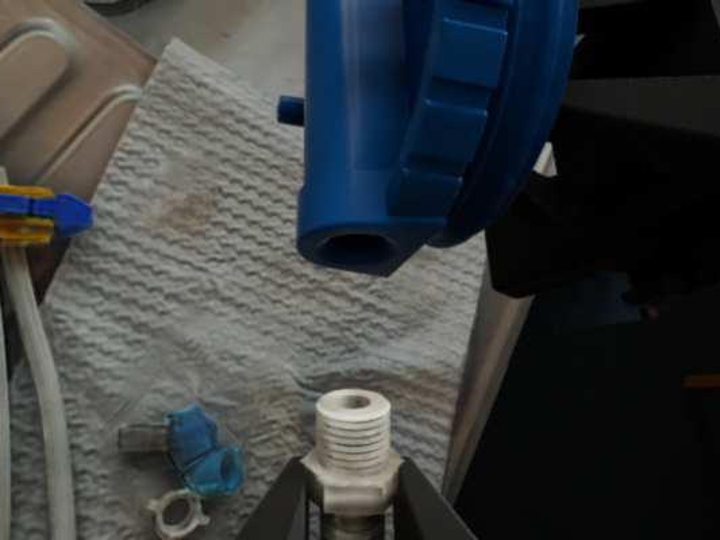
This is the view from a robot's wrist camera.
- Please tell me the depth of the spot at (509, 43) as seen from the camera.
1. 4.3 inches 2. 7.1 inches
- 1.
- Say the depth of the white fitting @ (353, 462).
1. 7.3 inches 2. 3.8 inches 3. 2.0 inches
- 2.
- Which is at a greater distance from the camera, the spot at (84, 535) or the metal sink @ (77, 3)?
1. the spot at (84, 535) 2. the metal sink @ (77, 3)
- 2.
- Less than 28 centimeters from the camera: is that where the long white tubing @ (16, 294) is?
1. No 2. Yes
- 2.
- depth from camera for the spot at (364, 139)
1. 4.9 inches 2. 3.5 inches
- 1.
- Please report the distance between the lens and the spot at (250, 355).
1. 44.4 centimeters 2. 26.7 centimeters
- 2.
